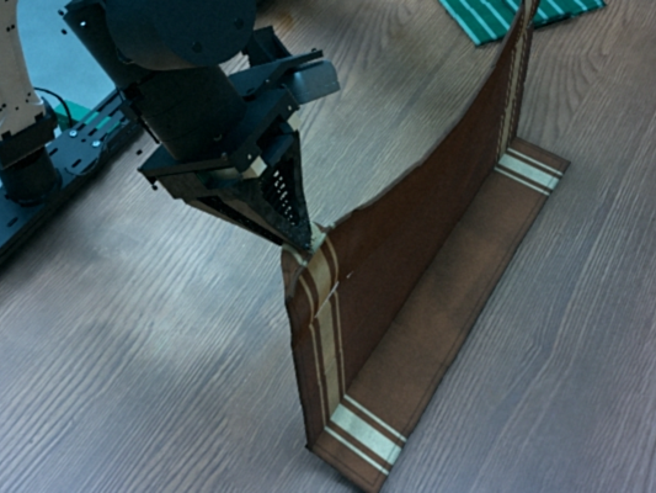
From this vantage point, how far off is the brown striped strip at (379,395)? Roughly is fine. Spell it out.
seventy-seven centimetres

Check whether the distance from the camera to the surface at (617,16) is below 300 centimetres.
yep

Estimate how far from the lens the surface at (499,200) is. Roughly is fine. Spell it out.
ninety-three centimetres

